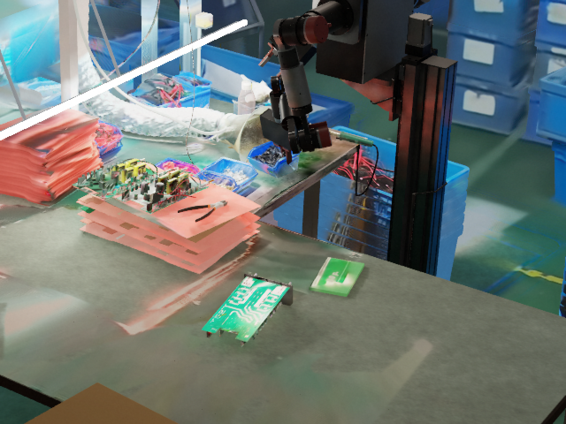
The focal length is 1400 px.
the fume extractor hood located at (235, 132) camera depth ... 443cm
direct distance pixel (336, 28)–the salmon-pink sheet located at (217, 193) ... 57cm
the salmon-pink sheet located at (217, 193) distance from viewpoint ... 397cm
camera-to-green circuit board located at (248, 314) distance ... 353cm
lens-to-pixel (426, 117) distance ... 408cm
